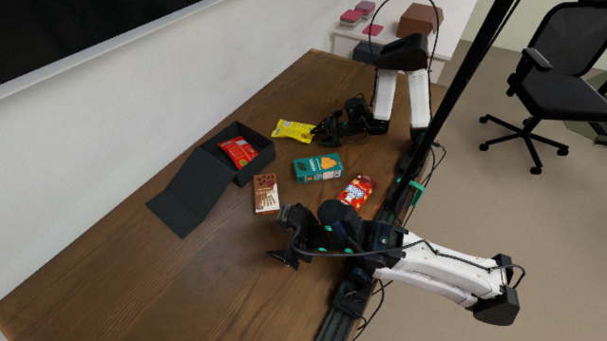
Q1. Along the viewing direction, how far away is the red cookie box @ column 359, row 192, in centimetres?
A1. 85

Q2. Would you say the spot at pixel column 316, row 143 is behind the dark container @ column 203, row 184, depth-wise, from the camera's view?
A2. Yep

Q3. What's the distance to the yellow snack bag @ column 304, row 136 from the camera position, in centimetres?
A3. 104

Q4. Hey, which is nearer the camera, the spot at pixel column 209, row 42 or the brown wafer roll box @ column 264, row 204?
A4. brown wafer roll box @ column 264, row 204

